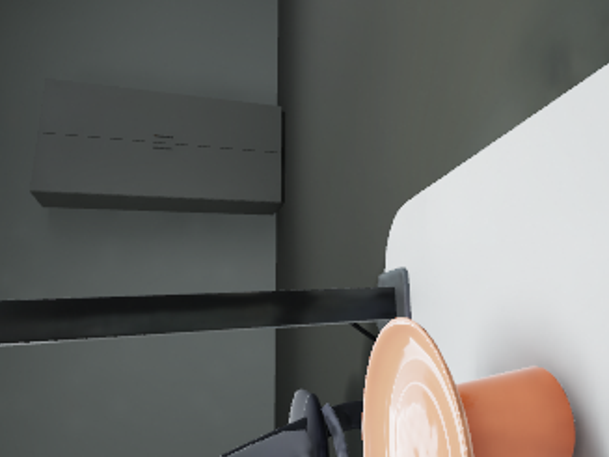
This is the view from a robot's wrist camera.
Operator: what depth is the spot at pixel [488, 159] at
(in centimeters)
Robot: 25.2 cm
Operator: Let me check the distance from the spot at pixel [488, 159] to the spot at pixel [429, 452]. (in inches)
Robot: 5.5 in
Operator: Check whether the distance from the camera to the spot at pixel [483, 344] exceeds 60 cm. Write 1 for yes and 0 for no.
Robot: 0
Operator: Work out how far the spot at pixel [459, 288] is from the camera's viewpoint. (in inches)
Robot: 11.0 in
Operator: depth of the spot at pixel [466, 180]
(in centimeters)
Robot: 27.5 cm
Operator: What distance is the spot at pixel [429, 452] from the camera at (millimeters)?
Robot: 187 mm
